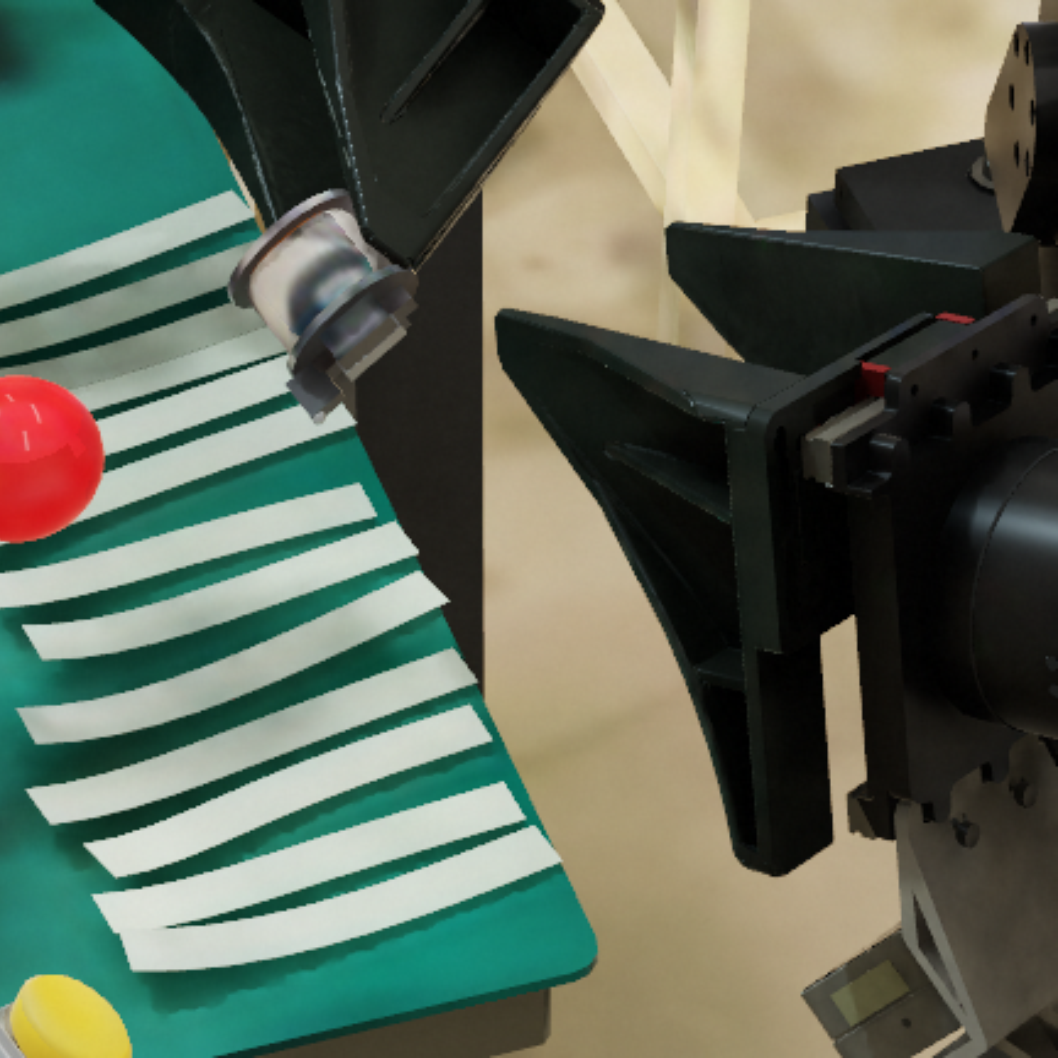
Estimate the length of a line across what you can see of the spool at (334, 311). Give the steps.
Physical span ≈ 3.6 cm
Opposite edges: (265, 230), (374, 359)
Span in pixels = √((374 - 265)² + (359 - 230)²) = 169 px
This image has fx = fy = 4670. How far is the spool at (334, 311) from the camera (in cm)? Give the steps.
Depth = focal length · physical span / span in pixels = 4670 · 3.6 / 169 = 99.5 cm
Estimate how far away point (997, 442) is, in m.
0.904
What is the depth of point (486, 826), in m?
1.004
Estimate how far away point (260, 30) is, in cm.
105.6
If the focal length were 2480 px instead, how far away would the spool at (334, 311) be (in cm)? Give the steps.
Depth = focal length · physical span / span in pixels = 2480 · 3.6 / 169 = 52.8 cm
